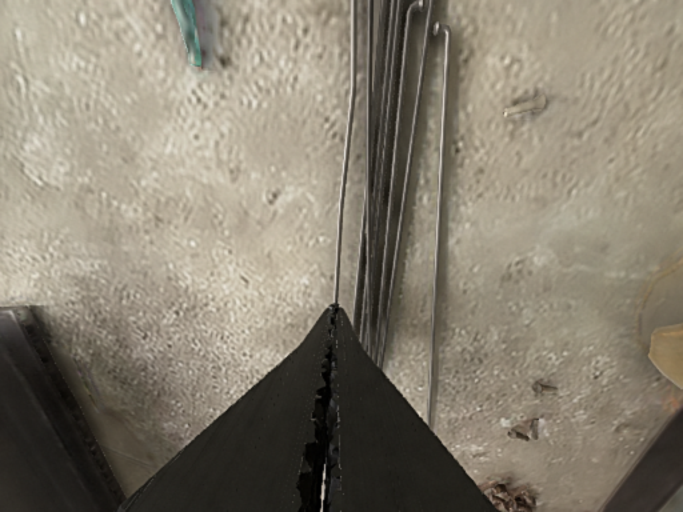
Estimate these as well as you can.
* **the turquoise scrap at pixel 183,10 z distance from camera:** 7.6cm
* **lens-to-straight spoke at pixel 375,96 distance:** 8.3cm
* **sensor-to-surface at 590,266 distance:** 9.9cm
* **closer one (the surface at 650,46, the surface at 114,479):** The surface at 650,46
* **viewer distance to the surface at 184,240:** 10.5cm
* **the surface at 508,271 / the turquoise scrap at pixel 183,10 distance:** 15.6cm
